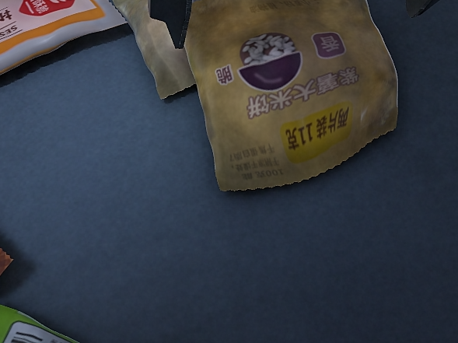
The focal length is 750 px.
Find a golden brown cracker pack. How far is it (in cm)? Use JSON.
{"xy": [274, 100], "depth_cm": 29.3}
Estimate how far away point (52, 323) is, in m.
0.26
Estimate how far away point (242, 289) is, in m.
0.26
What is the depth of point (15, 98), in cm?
33.8
